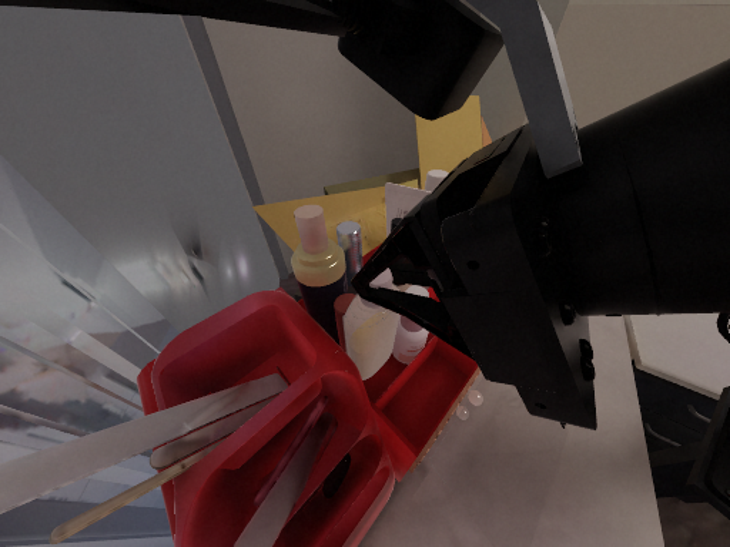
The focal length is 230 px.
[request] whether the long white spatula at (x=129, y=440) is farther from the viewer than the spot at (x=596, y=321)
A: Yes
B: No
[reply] B
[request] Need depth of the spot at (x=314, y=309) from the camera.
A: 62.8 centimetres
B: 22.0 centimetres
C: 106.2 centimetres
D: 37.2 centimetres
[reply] B
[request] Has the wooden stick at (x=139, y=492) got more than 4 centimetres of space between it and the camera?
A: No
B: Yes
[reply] B
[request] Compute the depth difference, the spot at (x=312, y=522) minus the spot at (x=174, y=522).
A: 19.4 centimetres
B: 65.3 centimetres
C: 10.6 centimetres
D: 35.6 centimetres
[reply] C
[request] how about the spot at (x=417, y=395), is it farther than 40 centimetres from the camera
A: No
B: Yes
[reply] A
